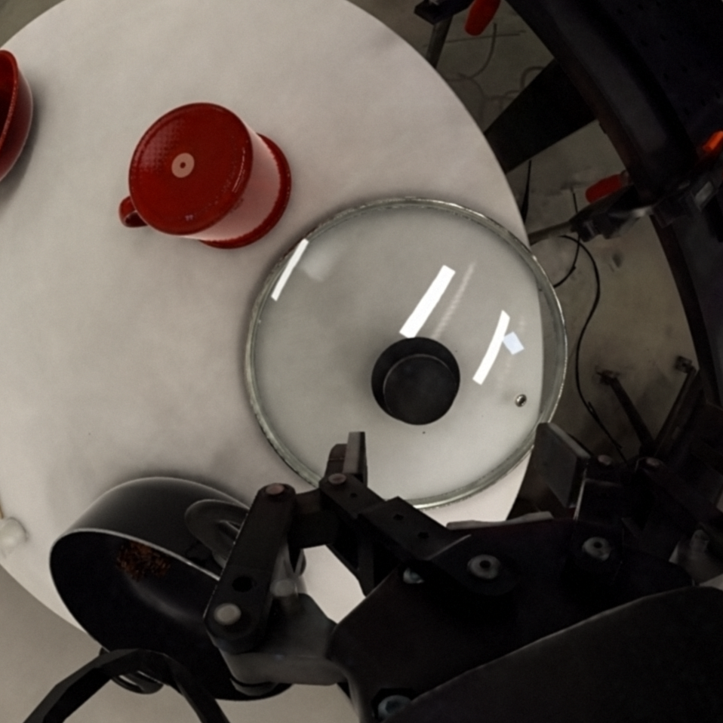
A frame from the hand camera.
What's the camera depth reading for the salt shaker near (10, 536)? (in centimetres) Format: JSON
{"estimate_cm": 32.4}

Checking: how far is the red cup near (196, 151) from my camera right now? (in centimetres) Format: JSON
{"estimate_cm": 17.3}

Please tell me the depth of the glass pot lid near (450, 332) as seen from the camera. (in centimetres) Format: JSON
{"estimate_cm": 24.7}

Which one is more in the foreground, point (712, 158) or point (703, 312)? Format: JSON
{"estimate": "point (712, 158)"}

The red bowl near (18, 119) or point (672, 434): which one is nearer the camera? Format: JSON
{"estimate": "red bowl near (18, 119)"}

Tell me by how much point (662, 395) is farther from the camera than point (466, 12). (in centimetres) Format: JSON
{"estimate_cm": 29.5}

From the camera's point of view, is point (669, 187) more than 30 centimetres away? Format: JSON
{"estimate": false}

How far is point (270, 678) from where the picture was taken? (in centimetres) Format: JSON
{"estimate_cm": 6.0}

